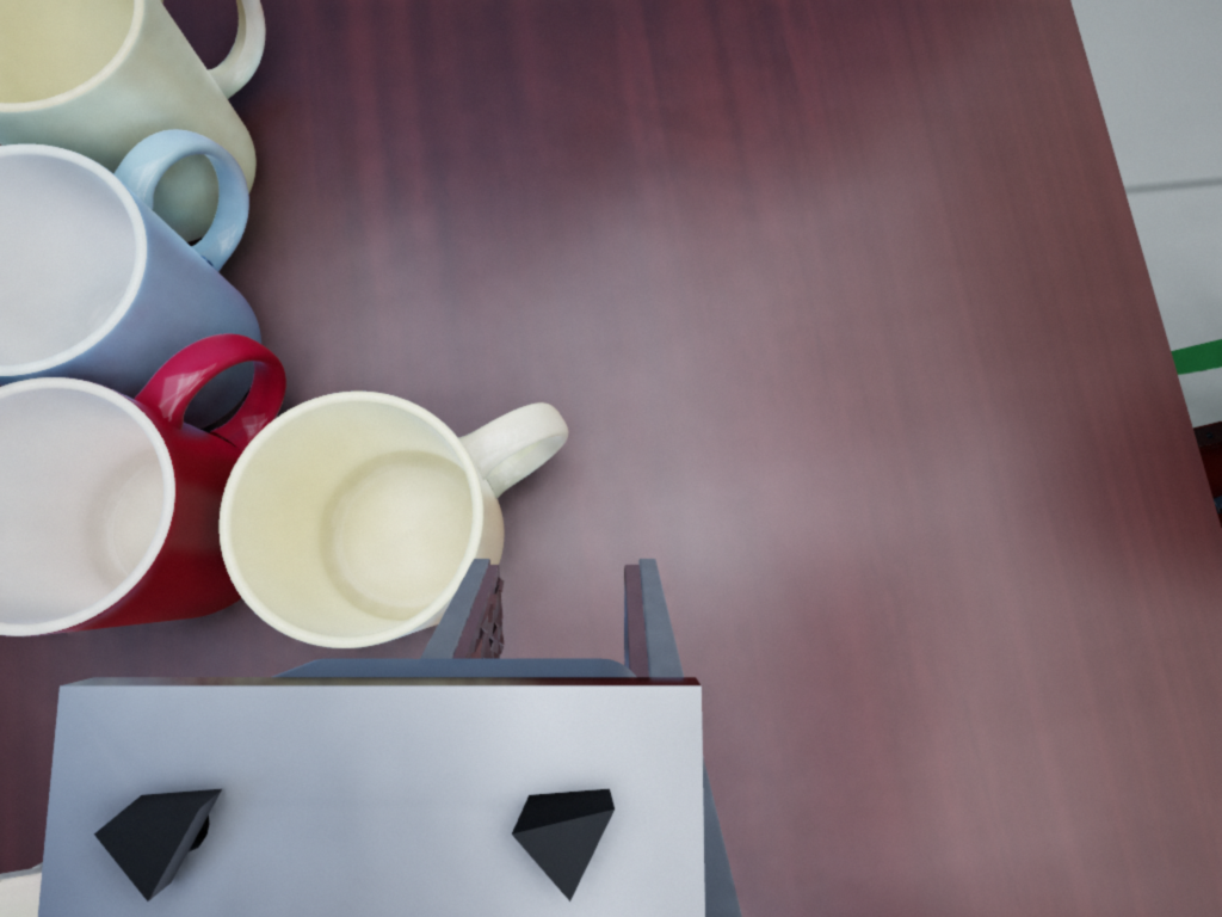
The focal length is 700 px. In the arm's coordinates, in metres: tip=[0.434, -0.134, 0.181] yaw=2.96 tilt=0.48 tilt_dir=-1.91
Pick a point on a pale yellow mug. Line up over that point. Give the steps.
Pale yellow mug: pixel (356, 547)
Where the gripper would land: (558, 593)
Offset right in the image ≈ -0.089 m
Offset up in the image ≈ 0.020 m
Image right, in the arm's axes = (cos(yaw), sin(yaw)) = (cos(2.96), sin(2.96)) = (-0.984, 0.181)
Image up, in the arm's axes = (-sin(yaw), cos(yaw)) = (-0.181, -0.984)
Move = offset right × image right + offset up × image up = -0.089 × (-0.984, 0.181) + 0.020 × (-0.181, -0.984) = (0.084, -0.036) m
New position = tip + move = (0.434, -0.134) + (0.084, -0.036) = (0.518, -0.170) m
Length of the move = √(0.084² + (-0.036)²) = 0.091 m
Lined up before the move (within 0.02 m)? 0.091 ≥ 0.02, so no
